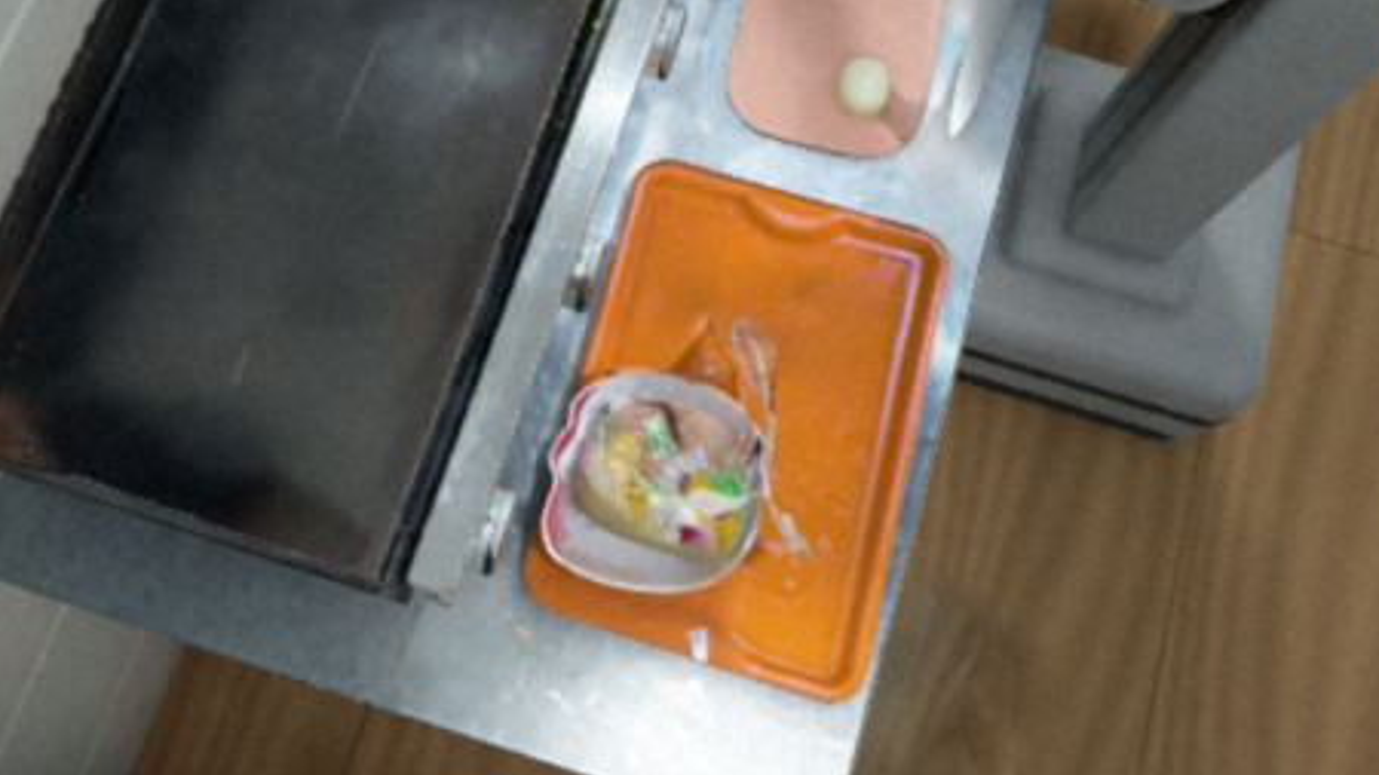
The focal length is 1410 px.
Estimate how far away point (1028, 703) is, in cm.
216.2
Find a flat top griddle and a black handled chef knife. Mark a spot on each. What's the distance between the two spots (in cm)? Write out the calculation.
Flat top griddle: pixel (323, 338), depth: about 116.4 cm
Black handled chef knife: pixel (966, 99), depth: about 152.4 cm
Gap across the image: about 66.9 cm
Depth gap = 152.4 - 116.4 = 36.0 cm
Straight-line distance = sqrt(gap across the image^2 + depth gap^2) = sqrt(66.9^2 + 36.0^2) = 76.0 cm
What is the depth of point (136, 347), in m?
1.152
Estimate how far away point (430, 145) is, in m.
1.225
